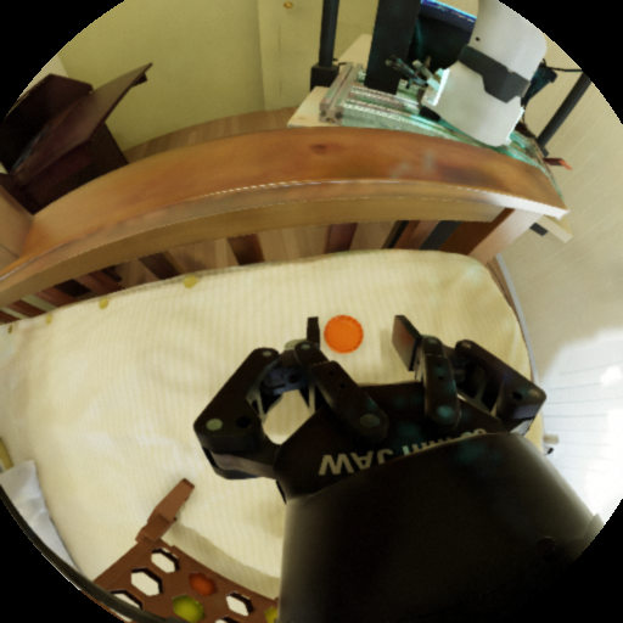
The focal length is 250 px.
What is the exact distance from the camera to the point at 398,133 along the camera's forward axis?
158 mm

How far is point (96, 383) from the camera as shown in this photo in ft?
0.573

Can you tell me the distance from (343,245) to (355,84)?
0.367 m

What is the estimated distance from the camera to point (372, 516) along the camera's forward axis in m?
0.029

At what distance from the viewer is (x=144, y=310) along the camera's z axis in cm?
20.7

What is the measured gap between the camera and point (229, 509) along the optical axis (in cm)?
16.6

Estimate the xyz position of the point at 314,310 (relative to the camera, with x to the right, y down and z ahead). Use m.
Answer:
(0.003, -0.001, 0.211)

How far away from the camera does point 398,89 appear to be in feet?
1.201

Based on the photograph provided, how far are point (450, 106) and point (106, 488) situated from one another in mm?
689

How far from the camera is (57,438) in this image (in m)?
0.153

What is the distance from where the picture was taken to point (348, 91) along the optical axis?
0.309m

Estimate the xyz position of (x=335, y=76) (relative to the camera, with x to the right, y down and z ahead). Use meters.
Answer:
(0.049, -0.482, 0.349)

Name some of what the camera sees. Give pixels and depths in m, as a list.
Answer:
- round game chip [344, 340]: 0.196 m

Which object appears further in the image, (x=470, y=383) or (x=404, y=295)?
(x=404, y=295)

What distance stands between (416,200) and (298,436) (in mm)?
202

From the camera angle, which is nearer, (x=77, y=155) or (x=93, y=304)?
(x=93, y=304)

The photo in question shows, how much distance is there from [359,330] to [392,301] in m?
0.048

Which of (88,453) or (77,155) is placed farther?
(77,155)
